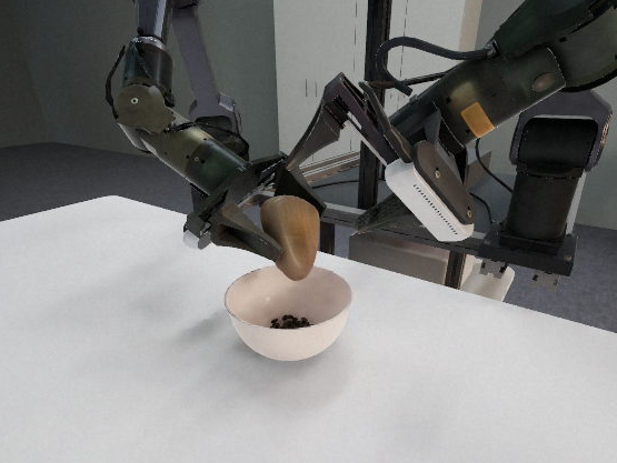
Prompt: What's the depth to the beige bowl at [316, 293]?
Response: I'd say 49.0 cm.

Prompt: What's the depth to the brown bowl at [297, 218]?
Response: I'd say 41.5 cm.

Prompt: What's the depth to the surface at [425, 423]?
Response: I'd say 33.9 cm.

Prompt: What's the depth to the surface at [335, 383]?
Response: I'd say 38.8 cm.

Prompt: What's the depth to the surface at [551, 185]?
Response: I'd say 48.4 cm.

